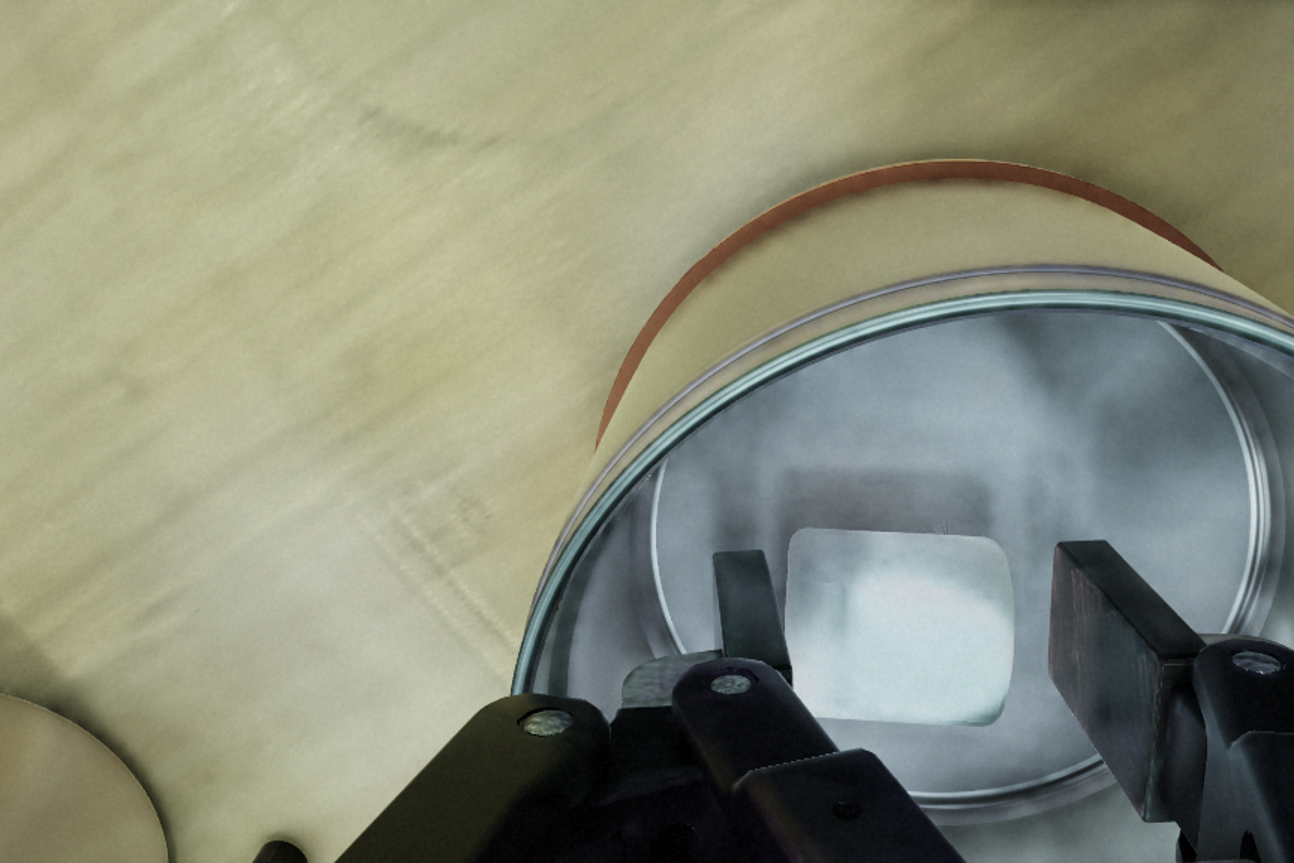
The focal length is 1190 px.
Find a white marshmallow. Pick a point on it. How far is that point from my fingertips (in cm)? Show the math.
Where the fingertips would meet: at (906, 602), depth: about 17.0 cm
White marshmallow: at (884, 646), depth: about 16.5 cm
Ahead = object depth - fingertip depth = 16.5 - 17.0 = -0.5 cm
Right of the fingertips: about -0.4 cm
Down from the fingertips: about 0.5 cm
Total distance = sqrt(ahead^2 + right^2 + down^2) = sqrt((-0.5)^2 + (-0.4)^2 + 0.5^2) = 0.8 cm
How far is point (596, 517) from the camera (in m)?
0.120
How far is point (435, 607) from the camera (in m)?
0.225
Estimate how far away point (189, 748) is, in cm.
23.9
